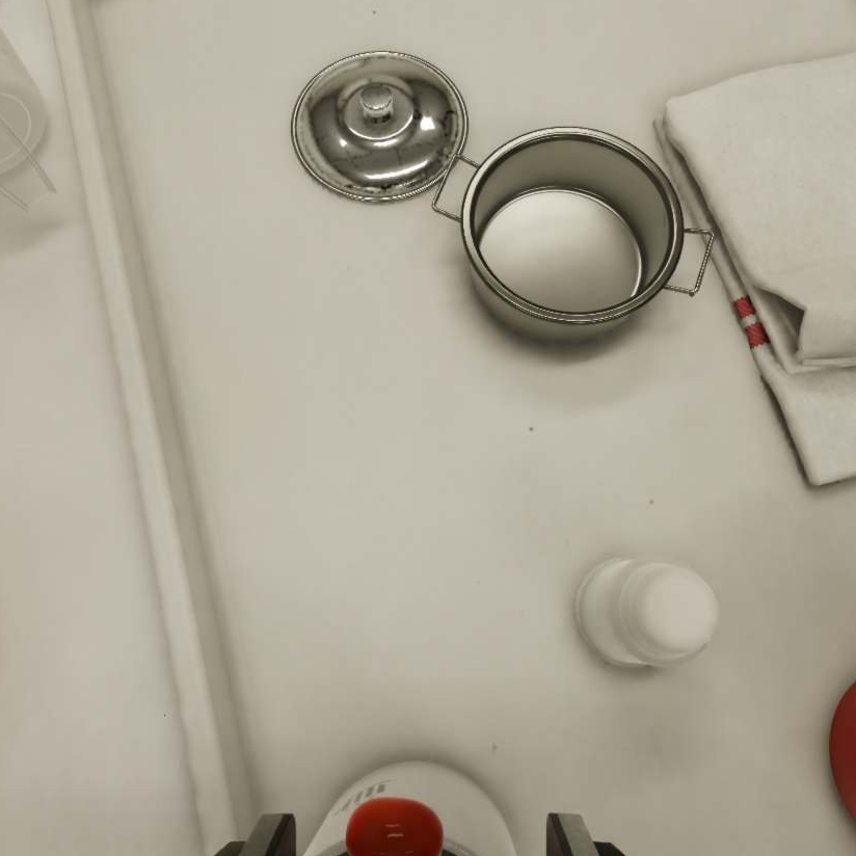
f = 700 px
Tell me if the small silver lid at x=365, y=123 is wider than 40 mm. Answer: Yep
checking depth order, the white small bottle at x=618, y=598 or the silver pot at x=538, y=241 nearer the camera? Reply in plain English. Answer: The white small bottle is nearer the lens.
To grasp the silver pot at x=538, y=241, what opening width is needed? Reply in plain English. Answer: It's about 100 mm across.
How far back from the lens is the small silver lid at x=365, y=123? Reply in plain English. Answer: 357 mm from the camera.
